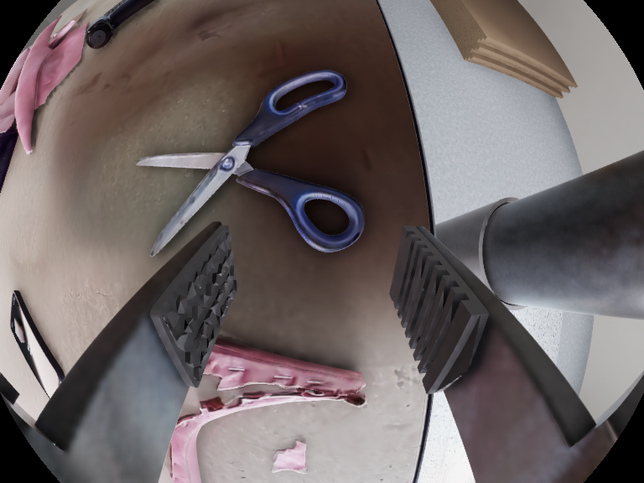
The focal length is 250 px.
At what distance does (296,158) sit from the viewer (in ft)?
0.578

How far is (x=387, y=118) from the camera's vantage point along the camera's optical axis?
0.182 meters

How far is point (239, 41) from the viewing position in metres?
0.190

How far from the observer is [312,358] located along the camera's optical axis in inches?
6.35

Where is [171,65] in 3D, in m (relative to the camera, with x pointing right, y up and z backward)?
(-0.167, 0.195, -0.186)

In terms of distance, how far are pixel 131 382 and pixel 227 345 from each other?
5.41 inches

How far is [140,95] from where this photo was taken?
182mm

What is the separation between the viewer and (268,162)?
175mm

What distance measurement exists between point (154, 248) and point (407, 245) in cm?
18.0

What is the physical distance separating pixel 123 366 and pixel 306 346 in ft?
0.496

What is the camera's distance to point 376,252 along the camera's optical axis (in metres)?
0.170

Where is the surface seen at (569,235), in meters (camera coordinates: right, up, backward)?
(0.232, 0.006, -0.145)

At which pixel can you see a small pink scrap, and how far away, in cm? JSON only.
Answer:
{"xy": [295, 462], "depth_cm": 14.8}

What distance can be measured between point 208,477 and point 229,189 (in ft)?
0.914

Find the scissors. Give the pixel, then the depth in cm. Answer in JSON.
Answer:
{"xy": [292, 199], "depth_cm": 16.2}

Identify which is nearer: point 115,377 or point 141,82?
point 115,377

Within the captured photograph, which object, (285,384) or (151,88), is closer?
(285,384)

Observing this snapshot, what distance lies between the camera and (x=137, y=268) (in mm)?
164

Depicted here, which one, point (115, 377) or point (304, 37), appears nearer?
point (115, 377)
